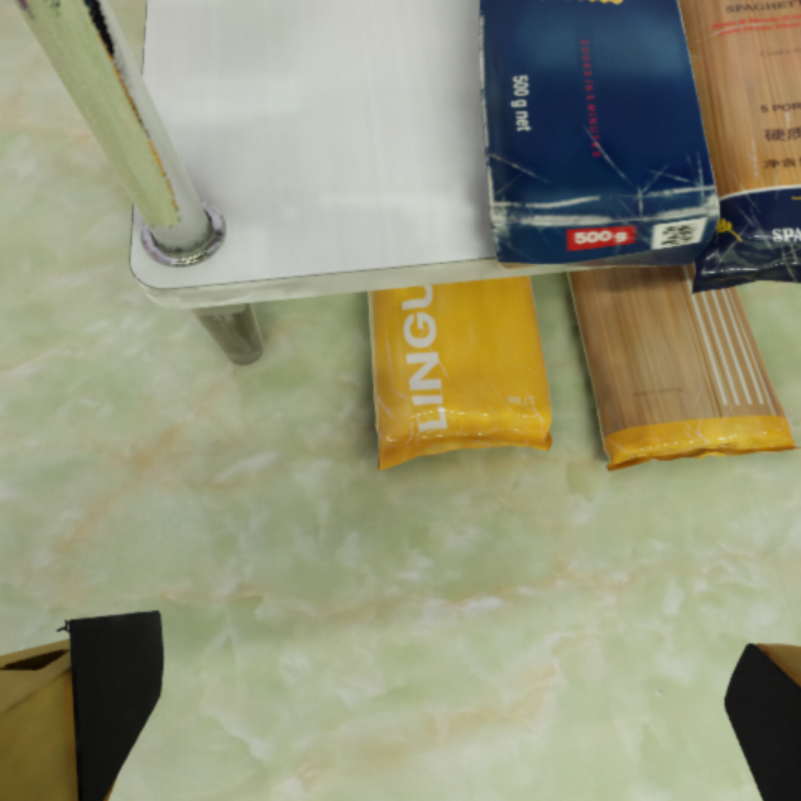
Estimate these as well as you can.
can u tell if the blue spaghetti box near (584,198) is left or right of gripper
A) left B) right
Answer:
B)
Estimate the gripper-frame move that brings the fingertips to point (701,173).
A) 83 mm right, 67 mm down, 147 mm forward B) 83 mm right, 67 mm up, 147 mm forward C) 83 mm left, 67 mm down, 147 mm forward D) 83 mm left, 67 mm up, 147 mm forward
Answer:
B)
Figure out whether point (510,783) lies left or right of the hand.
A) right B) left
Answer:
A)
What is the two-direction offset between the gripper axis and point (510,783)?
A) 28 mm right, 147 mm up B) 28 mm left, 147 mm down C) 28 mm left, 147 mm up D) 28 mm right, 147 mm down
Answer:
D)
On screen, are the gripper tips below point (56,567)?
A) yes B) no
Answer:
A)
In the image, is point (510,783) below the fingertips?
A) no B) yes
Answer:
B)
